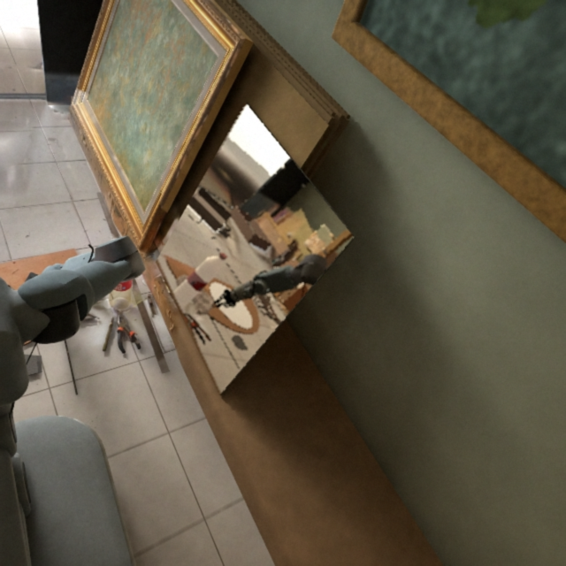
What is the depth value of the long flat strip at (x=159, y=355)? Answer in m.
About 1.71 metres.
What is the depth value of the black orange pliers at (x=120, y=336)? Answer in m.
About 1.70 metres.
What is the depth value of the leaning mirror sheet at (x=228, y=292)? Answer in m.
About 1.53 metres.
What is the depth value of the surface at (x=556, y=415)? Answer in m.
About 1.00 metres.
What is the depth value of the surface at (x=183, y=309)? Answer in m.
About 1.72 metres.
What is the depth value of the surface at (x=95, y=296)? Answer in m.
About 0.98 metres.
